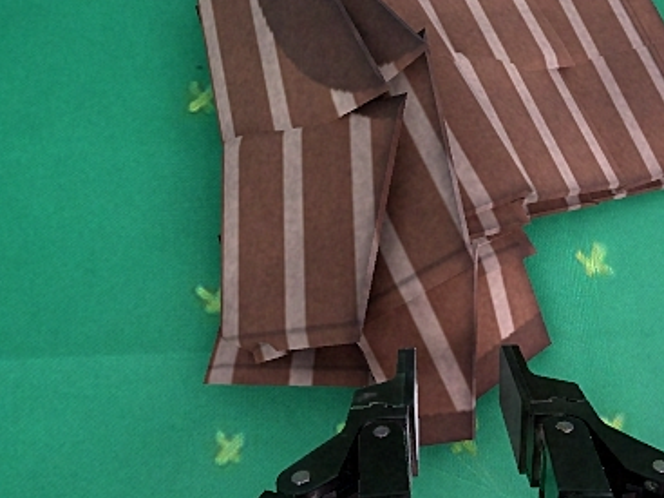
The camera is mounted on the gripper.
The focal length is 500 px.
What depth would a depth sensor at the camera report for the surface at (301, 133)?
A. 0.28 meters B. 0.12 meters C. 0.19 meters D. 0.42 meters
-> C
What's the camera depth reading for the surface at (420, 86)?
A. 0.09 meters B. 0.05 meters C. 0.17 meters
-> C
At what distance from the camera does the surface at (482, 64) appear?
A. 0.33 meters B. 0.22 meters
-> B
Depth to the striped shirt at (379, 180), please.
A. 0.17 meters B. 0.04 meters C. 0.08 meters D. 0.02 meters
-> A
Estimate the camera's range to the surface at (284, 328).
A. 0.11 meters B. 0.17 meters
-> B
What's the camera depth reading for the surface at (315, 272)?
A. 0.10 meters B. 0.17 meters
-> B
